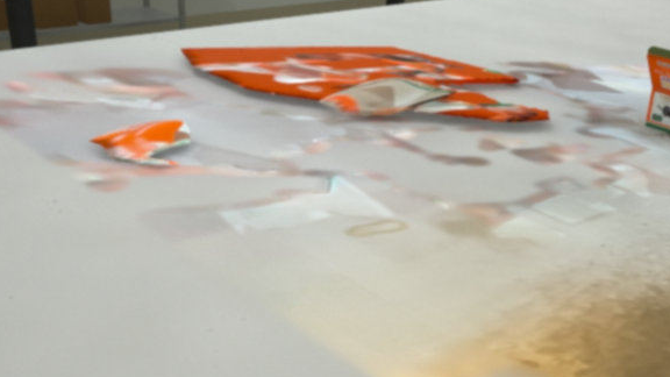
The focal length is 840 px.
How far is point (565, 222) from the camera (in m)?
0.74
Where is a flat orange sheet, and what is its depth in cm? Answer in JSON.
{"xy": [240, 71], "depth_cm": 108.0}
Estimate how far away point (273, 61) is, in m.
1.14
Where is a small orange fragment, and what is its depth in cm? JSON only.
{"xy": [125, 147], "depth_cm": 81.0}
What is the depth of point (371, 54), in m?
1.21
